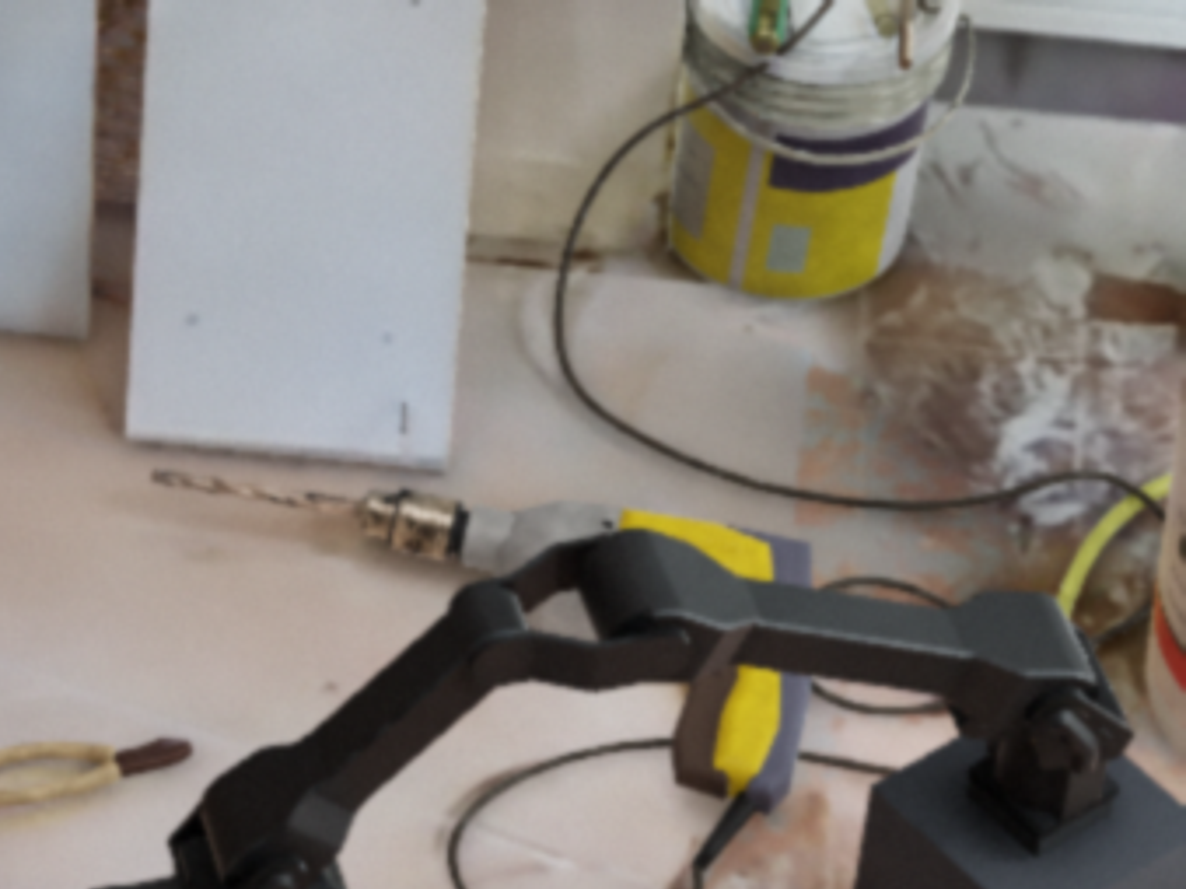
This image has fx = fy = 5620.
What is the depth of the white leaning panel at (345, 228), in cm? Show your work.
Physical size ≈ 21.5 cm
Edges: (136, 217), (465, 235)
Size in pixels = √((465 - 136)² + (235 - 217)²) = 329 px
Distance from the camera = focal length · physical size / size in pixels = 5620 · 21.5 / 329 = 367.3 cm
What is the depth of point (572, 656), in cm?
305.6
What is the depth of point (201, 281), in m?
3.692
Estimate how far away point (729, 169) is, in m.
3.799
